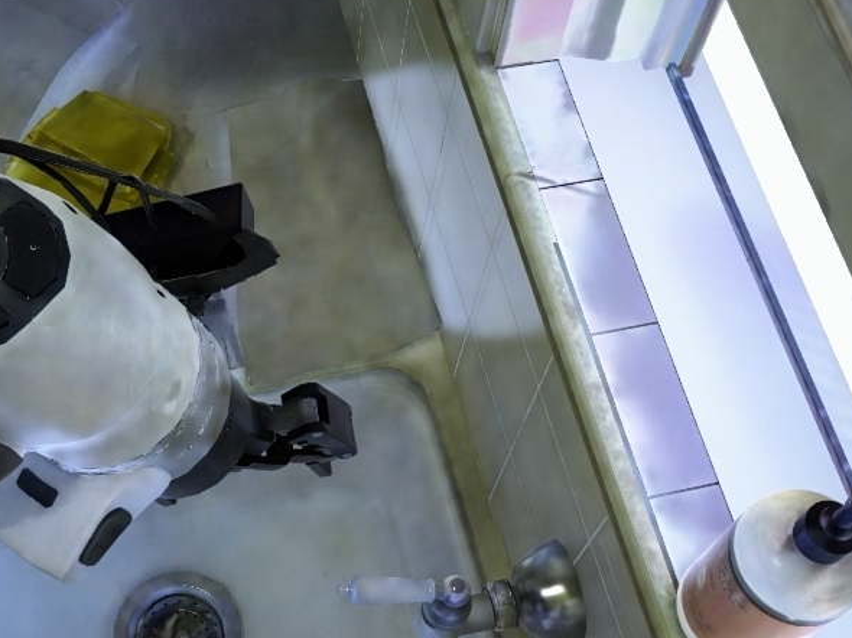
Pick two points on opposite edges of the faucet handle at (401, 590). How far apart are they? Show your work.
Physical size ~ 8.4 cm
Edges: (336, 590), (470, 590)
Size in pixels = 470 - 336 = 134 px
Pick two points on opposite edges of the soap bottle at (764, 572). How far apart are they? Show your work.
Physical size ~ 6.4 cm
Edges: (724, 532), (821, 629)
Size in pixels = sqrt((821 - 724)**2 + (629 - 532)**2) = 137 px
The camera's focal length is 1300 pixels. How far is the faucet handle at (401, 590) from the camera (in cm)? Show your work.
Distance from the camera = focal length * physical size / size in pixels = 1300 * 8.4 / 134 = 81.5 cm
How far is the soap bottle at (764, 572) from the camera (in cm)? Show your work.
Distance from the camera = focal length * physical size / size in pixels = 1300 * 6.4 / 137 = 60.7 cm
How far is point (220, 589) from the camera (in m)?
1.186
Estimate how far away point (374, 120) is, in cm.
120.1
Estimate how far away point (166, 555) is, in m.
1.198
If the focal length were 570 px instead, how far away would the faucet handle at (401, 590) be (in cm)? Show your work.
Distance from the camera = focal length * physical size / size in pixels = 570 * 8.4 / 134 = 35.7 cm
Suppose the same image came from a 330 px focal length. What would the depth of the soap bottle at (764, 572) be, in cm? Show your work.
Distance from the camera = focal length * physical size / size in pixels = 330 * 6.4 / 137 = 15.4 cm
